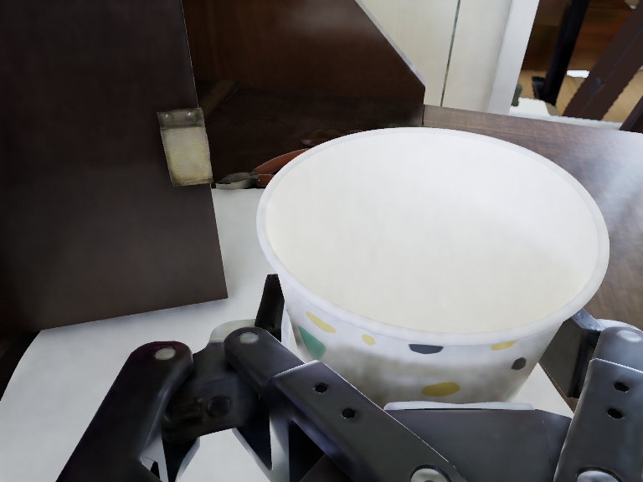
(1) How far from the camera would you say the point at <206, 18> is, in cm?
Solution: 55.1 cm
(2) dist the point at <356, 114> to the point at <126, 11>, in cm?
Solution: 36.2 cm
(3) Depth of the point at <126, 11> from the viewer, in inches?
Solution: 7.7 in
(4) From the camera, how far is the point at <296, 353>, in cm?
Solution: 28.2 cm
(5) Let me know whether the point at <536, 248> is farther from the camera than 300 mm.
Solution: No
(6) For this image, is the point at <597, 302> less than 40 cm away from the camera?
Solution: Yes
